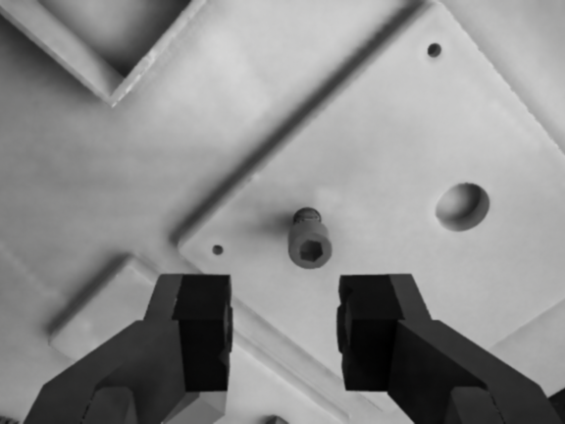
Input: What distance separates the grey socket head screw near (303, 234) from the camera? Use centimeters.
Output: 14.7 centimeters
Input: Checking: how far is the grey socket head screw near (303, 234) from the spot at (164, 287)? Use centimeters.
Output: 5.6 centimeters
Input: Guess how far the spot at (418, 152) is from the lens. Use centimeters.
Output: 15.6 centimeters
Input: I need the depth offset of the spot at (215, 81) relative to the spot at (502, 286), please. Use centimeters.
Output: -2.6 centimeters
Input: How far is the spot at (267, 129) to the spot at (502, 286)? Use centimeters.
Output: 9.8 centimeters
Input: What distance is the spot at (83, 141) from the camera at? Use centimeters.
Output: 16.2 centimeters
